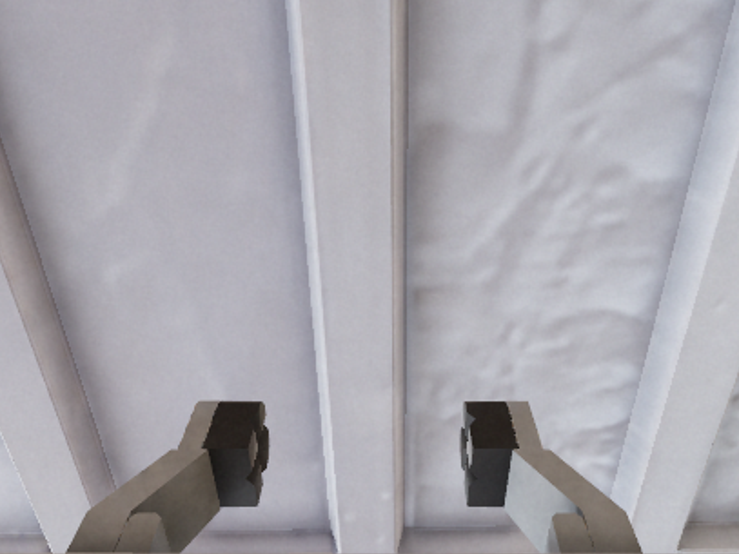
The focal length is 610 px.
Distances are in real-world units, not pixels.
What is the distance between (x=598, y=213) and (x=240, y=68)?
0.129 metres

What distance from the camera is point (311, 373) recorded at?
24.6 centimetres

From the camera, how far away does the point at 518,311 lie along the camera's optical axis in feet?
0.759

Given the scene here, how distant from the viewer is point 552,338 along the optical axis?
0.237m

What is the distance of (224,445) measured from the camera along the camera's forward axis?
0.406 ft

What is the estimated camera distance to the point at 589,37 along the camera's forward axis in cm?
18.6

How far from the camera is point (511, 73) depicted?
0.192 m

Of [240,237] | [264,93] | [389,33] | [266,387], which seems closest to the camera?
[389,33]

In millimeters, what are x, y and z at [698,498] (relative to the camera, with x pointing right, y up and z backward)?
(156, -105, -278)

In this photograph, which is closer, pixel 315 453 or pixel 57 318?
pixel 57 318

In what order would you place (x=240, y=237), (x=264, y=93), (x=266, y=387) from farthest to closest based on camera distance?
(x=266, y=387)
(x=240, y=237)
(x=264, y=93)

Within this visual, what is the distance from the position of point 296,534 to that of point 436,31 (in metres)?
0.230

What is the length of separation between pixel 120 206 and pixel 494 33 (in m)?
0.136

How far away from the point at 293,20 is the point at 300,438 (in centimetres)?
16.6

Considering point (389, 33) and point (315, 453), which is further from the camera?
point (315, 453)

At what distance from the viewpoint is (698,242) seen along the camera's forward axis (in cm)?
20.7

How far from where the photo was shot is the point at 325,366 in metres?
0.229

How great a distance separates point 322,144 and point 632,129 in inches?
3.99

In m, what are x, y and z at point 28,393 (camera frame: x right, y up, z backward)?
(-0.132, -0.045, -0.237)

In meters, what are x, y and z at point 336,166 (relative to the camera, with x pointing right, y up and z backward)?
(-0.010, 0.034, -0.193)

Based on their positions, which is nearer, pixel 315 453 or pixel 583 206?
pixel 583 206

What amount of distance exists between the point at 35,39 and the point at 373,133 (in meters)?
0.106

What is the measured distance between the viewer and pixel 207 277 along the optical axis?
22.7 centimetres
